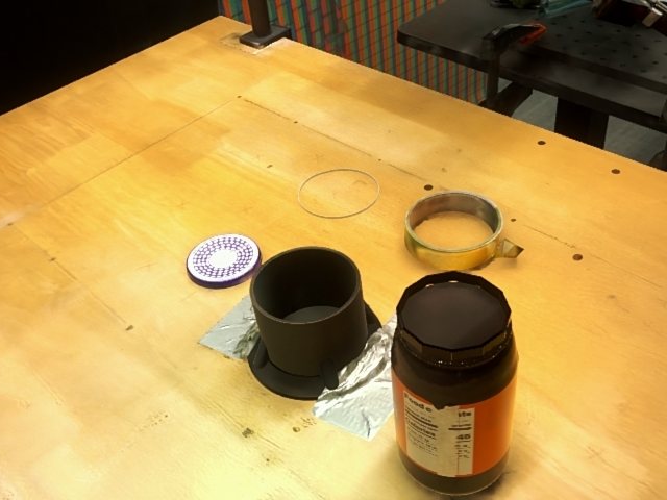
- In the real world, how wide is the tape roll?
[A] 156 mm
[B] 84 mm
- [B] 84 mm
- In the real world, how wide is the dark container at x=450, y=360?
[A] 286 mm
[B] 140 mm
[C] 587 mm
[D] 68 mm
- [D] 68 mm
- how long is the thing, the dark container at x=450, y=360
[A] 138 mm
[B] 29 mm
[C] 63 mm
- [A] 138 mm
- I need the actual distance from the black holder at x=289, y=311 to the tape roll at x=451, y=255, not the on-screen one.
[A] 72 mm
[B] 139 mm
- [B] 139 mm
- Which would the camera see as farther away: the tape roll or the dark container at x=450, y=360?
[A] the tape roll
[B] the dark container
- [A] the tape roll
